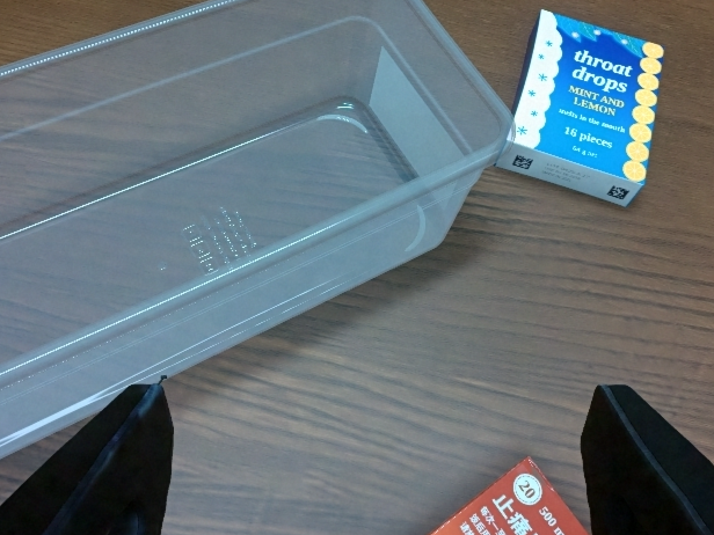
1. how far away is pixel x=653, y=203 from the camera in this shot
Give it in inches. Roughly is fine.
roughly 17 inches
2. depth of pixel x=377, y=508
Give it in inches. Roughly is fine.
roughly 13 inches
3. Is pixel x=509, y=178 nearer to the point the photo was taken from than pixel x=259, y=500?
nope
